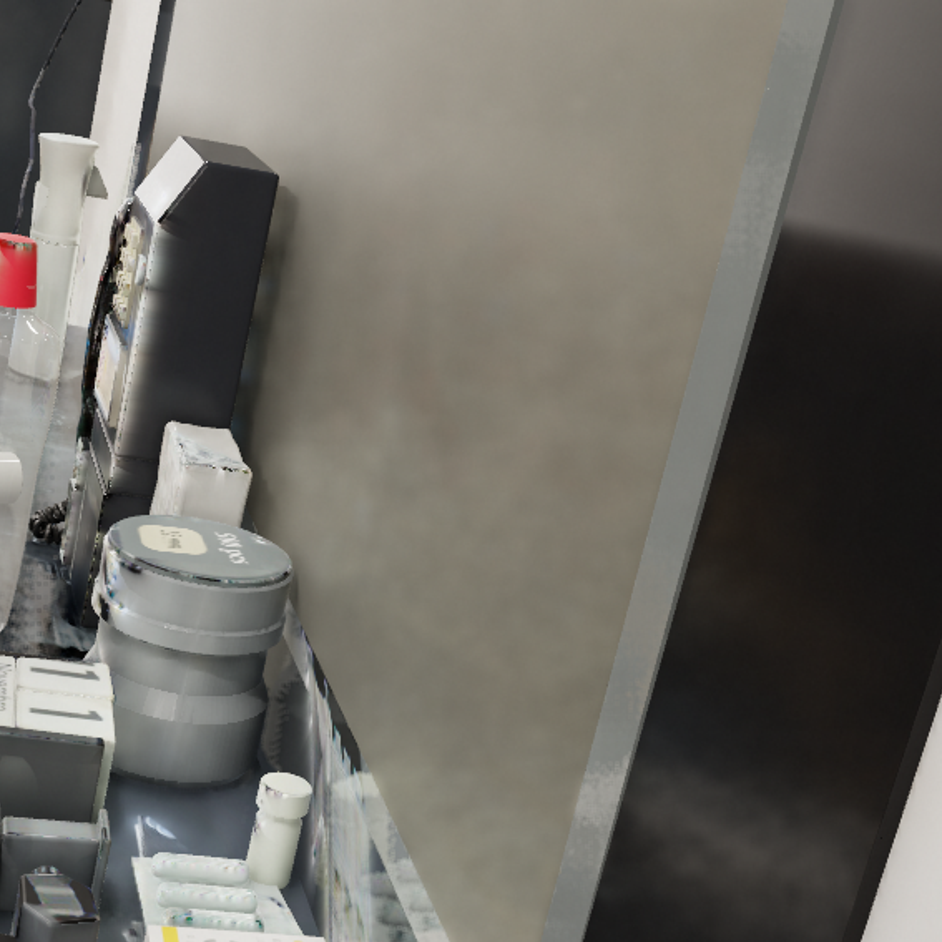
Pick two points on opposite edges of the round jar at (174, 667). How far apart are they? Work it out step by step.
Actual size ≈ 11.1 cm
Edges: (89, 651), (265, 685)
Size in pixels = sqrt((265 - 89)^2 + (685 - 651)^2) = 179 px
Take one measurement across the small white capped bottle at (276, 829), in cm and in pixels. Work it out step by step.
Actual size ≈ 6.3 cm
Edges: (264, 885), (289, 774)
Size in pixels = sqrt((289 - 264)^2 + (885 - 774)^2) = 114 px
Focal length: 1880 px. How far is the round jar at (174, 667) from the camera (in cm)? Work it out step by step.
Depth = focal length * actual size / size in pixels = 1880 * 11.1 / 179 = 116.6 cm
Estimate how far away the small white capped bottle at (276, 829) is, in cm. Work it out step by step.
Depth = focal length * actual size / size in pixels = 1880 * 6.3 / 114 = 103.9 cm
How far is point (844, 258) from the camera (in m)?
0.55
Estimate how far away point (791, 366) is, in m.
0.57
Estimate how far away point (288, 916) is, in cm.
101.2
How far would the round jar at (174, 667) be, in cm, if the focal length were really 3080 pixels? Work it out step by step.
Depth = focal length * actual size / size in pixels = 3080 * 11.1 / 179 = 191.0 cm
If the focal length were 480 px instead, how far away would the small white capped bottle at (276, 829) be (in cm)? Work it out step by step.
Depth = focal length * actual size / size in pixels = 480 * 6.3 / 114 = 26.5 cm
